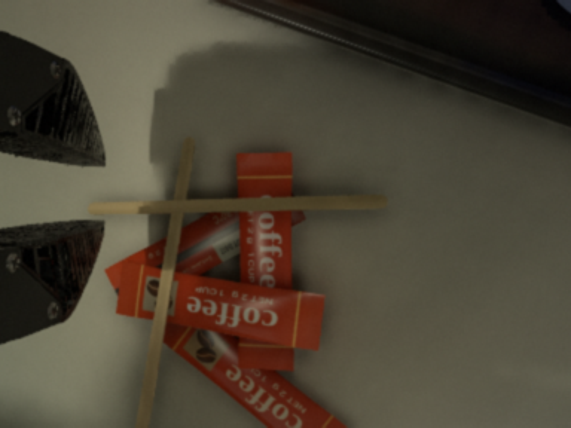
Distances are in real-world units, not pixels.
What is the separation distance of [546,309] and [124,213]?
0.19 m

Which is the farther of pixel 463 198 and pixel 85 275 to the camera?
pixel 463 198

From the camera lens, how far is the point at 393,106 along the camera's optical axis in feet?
0.74

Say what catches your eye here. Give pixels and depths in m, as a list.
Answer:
- coffee sachet (220, 312): 0.223 m
- stirrer (226, 204): 0.225 m

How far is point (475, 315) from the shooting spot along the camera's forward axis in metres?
0.22

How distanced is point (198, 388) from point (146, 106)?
13.8 centimetres

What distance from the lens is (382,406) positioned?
9.06 inches

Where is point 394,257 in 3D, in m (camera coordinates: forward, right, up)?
(0.228, 0.049, -0.020)

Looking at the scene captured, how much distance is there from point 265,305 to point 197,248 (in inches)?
1.68

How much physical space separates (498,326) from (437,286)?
31mm

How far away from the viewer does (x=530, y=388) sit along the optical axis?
0.728 feet

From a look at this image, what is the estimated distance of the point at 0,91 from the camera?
0.12 meters

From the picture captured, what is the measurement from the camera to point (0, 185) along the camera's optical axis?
0.827ft

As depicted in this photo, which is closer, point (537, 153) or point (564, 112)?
point (564, 112)

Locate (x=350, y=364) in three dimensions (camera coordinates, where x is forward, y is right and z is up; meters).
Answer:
(0.232, 0.030, -0.069)

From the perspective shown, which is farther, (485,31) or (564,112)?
(485,31)

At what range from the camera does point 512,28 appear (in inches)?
8.52

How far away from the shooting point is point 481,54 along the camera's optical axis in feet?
0.72
